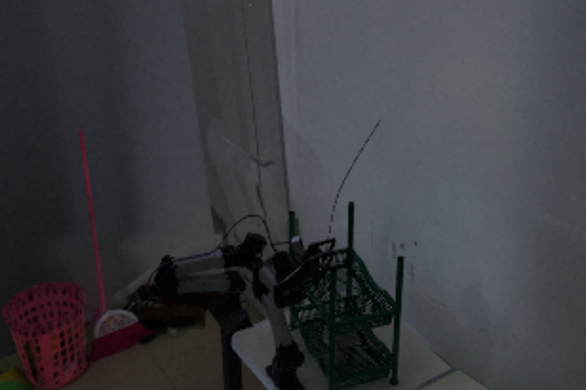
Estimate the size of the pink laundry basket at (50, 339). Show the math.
Physical span ≈ 47.2 cm
Edge pixels: (43, 283), (43, 387)
Span in the image = 387 - 283 = 104 px
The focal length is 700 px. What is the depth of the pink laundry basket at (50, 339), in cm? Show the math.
Depth = focal length · physical span / span in the image = 700 · 47.2 / 104 = 317.7 cm
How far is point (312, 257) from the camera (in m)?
2.00
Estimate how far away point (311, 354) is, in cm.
236.0
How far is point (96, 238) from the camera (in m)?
3.38
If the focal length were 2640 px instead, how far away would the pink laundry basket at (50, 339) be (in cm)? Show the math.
Depth = focal length · physical span / span in the image = 2640 · 47.2 / 104 = 1198.2 cm
